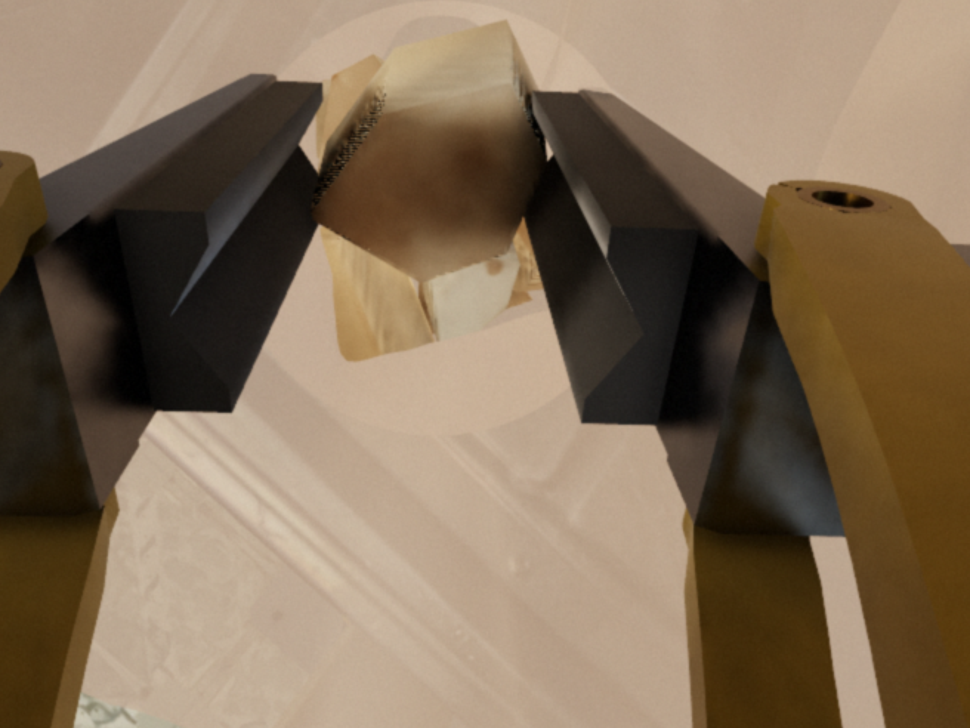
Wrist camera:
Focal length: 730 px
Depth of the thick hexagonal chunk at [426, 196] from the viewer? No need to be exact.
I'd say 11 centimeters.
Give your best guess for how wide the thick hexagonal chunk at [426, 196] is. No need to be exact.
Approximately 3 centimeters.
